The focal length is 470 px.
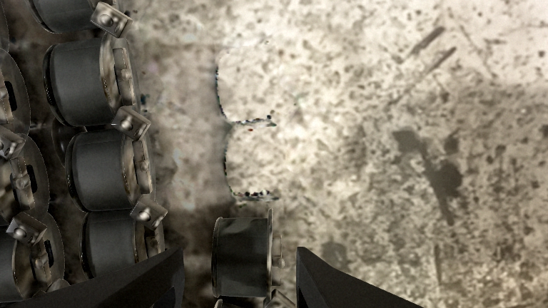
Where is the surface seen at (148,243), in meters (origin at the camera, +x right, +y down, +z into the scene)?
(-0.045, 0.032, 0.169)

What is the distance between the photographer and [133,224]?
162 millimetres

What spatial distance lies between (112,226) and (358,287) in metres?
0.10

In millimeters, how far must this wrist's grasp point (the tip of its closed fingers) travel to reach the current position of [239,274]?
11

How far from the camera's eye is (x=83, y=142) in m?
0.16

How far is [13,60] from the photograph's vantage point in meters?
0.17

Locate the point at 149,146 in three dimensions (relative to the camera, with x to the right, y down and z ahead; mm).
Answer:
(-49, -3, 183)

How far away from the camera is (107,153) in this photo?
0.16 metres

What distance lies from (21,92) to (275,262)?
0.378 feet

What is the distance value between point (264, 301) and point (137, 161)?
2.68 inches

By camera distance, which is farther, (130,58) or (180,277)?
(130,58)

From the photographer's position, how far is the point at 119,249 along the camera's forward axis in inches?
6.42

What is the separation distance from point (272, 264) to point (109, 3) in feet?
0.35

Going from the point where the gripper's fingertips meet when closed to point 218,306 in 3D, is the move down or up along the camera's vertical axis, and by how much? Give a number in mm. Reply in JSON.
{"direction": "down", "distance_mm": 23}

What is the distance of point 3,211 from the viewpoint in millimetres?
157

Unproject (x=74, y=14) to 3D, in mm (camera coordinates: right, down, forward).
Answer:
(-64, -45, 150)

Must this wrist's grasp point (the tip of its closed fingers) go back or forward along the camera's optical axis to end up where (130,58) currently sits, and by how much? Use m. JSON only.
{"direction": "forward", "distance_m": 0.019}

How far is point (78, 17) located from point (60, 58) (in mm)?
15

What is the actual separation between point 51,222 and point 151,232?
49 millimetres

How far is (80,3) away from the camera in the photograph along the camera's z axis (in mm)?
147

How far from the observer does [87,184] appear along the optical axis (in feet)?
0.52

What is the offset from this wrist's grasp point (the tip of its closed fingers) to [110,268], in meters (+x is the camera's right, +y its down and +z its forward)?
(-0.046, 0.004, 0.010)

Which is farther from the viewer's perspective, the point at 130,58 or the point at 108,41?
the point at 130,58

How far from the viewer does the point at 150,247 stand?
170 mm
